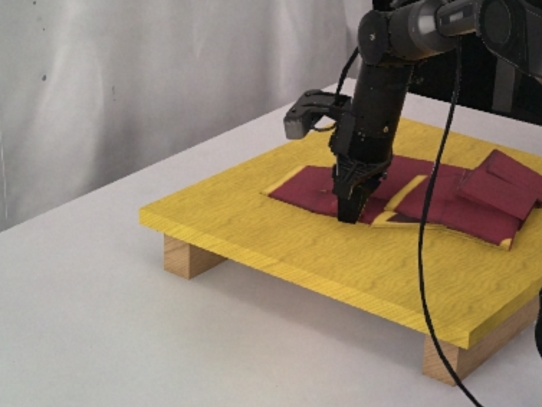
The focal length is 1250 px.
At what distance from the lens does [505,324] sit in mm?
1351

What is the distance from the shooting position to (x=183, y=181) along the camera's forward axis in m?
1.758

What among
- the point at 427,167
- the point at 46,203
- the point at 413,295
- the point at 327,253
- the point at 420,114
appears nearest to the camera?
the point at 413,295

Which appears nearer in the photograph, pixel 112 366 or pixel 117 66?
pixel 112 366

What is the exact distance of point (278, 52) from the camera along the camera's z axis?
2194 millimetres

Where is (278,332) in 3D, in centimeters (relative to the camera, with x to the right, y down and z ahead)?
(0.8, 14.3, 138.2)

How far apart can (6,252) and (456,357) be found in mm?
586

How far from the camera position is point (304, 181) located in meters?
1.541

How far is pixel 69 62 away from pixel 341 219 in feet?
1.690

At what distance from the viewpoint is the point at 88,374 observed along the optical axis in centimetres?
129.5

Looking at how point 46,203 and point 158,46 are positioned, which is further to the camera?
point 158,46

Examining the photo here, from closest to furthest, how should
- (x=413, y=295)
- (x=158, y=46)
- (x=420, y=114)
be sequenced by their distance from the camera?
(x=413, y=295) → (x=158, y=46) → (x=420, y=114)

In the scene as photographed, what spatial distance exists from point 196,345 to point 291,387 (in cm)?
12.8

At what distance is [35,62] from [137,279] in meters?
0.392

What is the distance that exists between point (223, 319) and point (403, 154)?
39.1 centimetres

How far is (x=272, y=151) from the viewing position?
5.414 ft

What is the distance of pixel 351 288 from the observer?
1.307 metres

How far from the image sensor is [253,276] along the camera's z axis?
150.2 cm

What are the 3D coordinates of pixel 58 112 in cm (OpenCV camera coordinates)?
(-29.6, -12.6, 176.3)

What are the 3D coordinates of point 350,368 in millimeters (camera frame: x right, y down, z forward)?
(83, 174, 1317)

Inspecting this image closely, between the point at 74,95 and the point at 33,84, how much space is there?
0.067 meters

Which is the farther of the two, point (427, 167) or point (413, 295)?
point (427, 167)

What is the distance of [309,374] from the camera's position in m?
1.305
